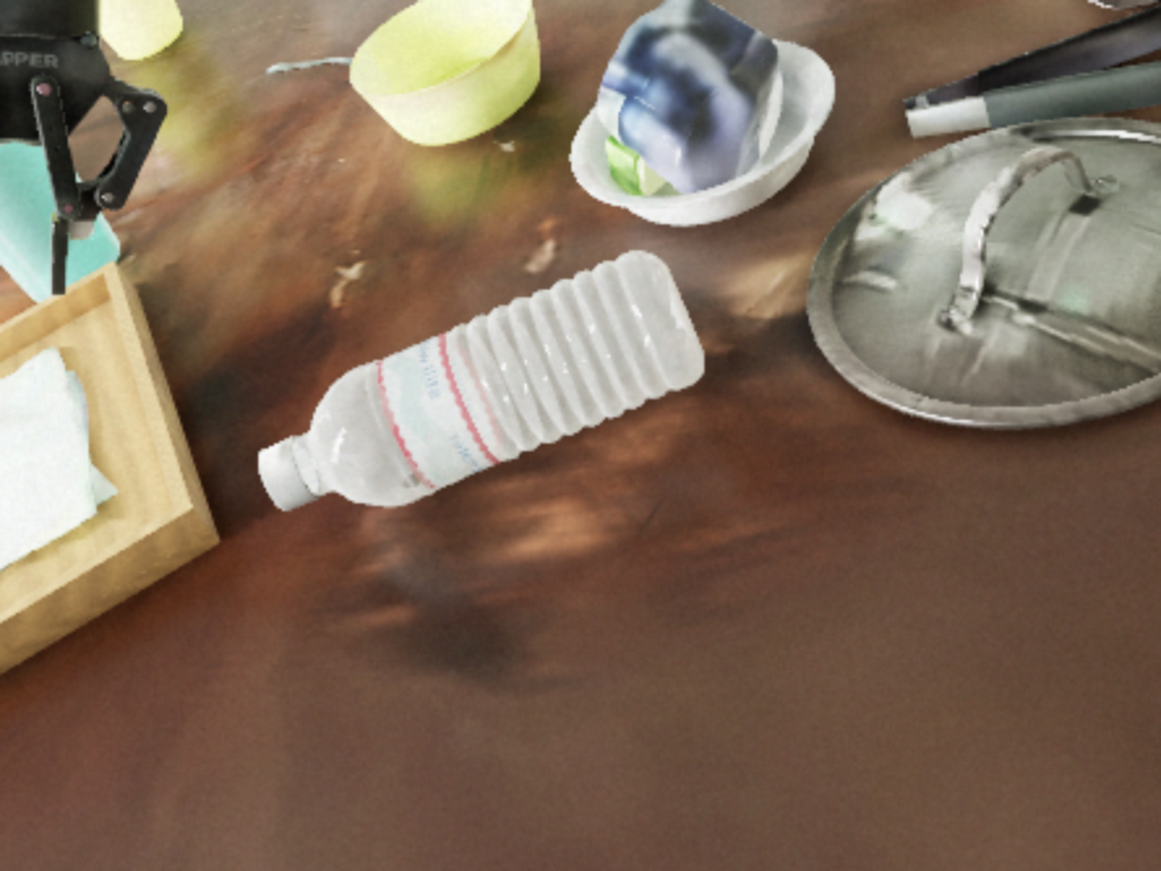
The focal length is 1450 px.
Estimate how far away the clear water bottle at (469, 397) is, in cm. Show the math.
Real size ≈ 18.0 cm
Edges: (300, 469), (685, 307)
Apparent size = √((685 - 300)² + (469 - 307)²) = 418 px
Distance from the camera = focal length · real size / apparent size = 1450 · 18.0 / 418 = 62.4 cm
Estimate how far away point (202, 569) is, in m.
0.663
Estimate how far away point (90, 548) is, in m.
0.692
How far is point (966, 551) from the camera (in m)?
0.516
